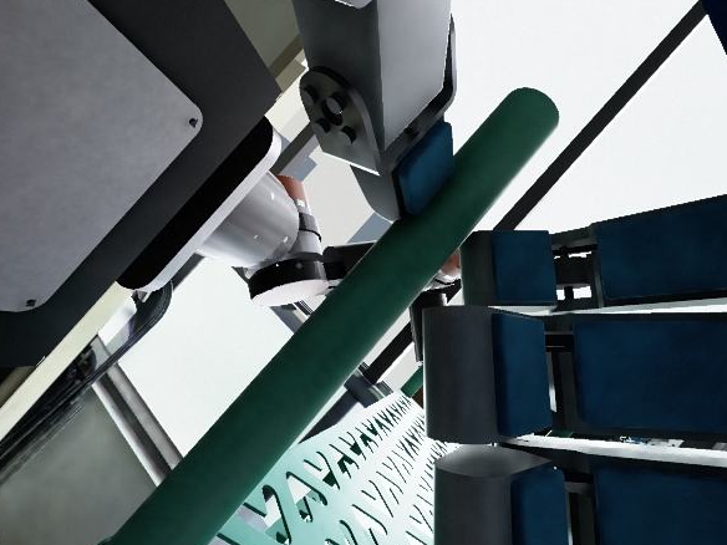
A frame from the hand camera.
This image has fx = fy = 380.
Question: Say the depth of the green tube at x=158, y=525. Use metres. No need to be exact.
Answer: 0.09 m

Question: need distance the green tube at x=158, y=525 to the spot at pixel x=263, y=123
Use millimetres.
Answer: 296 mm

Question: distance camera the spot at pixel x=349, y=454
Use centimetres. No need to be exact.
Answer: 25 cm

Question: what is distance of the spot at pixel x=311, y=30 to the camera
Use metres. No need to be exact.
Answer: 0.07 m

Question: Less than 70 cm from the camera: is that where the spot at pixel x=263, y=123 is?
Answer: yep

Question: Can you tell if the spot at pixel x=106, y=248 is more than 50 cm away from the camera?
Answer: nope

